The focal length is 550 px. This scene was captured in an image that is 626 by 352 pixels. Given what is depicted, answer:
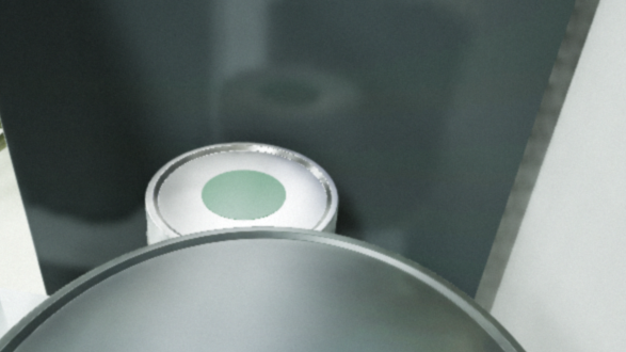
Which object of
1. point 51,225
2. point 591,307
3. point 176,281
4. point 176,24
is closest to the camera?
point 176,281

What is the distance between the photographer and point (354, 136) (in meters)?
0.305

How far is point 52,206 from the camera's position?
367mm

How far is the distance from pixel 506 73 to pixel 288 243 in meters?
0.145

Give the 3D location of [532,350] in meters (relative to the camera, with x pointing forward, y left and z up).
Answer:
(0.288, -0.115, -0.091)

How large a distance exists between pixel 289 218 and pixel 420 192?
0.325 ft

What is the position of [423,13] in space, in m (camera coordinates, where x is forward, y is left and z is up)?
(0.264, -0.053, 0.078)

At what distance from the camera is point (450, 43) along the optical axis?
269 millimetres

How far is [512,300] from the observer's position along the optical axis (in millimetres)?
335

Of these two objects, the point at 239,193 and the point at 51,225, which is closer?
the point at 239,193

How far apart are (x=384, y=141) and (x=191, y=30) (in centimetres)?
11.7

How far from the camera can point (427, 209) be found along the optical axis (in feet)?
1.063

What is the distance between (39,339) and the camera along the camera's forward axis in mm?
164

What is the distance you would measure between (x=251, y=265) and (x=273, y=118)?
0.127 metres

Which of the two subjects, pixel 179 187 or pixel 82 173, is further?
pixel 82 173

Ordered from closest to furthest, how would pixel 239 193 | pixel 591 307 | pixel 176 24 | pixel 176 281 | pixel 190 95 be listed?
1. pixel 176 281
2. pixel 591 307
3. pixel 239 193
4. pixel 176 24
5. pixel 190 95

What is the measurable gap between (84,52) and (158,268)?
0.537ft

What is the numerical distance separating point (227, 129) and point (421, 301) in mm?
167

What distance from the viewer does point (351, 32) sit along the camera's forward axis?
274 mm

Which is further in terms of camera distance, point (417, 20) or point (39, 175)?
point (39, 175)

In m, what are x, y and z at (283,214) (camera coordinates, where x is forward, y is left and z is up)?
(0.253, 0.014, -0.018)

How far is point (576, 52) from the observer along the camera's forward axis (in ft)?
1.487

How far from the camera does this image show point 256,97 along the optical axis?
301 mm
